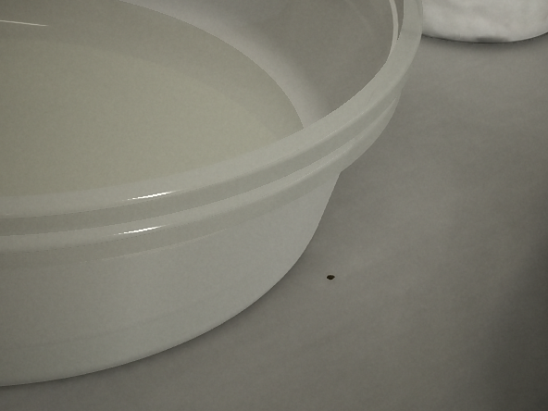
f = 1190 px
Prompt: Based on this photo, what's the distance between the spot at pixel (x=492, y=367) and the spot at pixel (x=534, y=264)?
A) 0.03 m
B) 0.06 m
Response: B

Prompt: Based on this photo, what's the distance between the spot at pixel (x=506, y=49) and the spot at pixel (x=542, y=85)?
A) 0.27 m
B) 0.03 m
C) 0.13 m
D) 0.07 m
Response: B

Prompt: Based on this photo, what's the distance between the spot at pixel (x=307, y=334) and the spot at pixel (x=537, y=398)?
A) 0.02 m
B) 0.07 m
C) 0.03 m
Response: B

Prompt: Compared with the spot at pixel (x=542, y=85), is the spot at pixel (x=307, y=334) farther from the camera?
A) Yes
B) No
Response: B

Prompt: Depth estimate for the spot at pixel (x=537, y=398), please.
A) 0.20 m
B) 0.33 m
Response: B

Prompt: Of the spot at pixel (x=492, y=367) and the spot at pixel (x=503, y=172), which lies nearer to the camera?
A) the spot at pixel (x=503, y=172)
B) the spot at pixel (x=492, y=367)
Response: B

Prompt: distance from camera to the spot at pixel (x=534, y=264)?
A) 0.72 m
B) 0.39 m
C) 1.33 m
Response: B

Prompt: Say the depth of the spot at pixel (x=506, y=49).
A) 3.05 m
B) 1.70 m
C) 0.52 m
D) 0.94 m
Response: C

